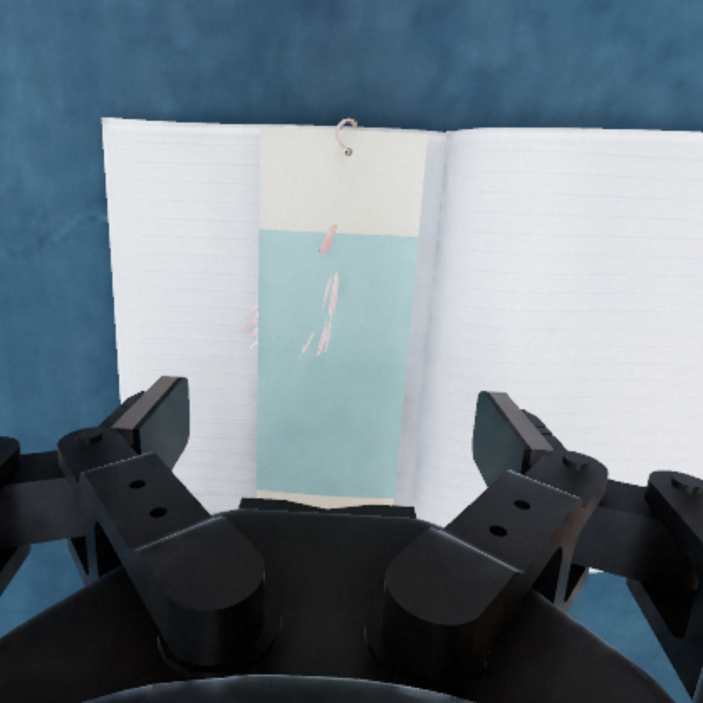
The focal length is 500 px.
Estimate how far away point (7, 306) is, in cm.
24.3
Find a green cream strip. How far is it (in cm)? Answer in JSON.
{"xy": [334, 346], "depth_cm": 23.0}
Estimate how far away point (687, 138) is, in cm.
20.4
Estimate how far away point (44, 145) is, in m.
0.23
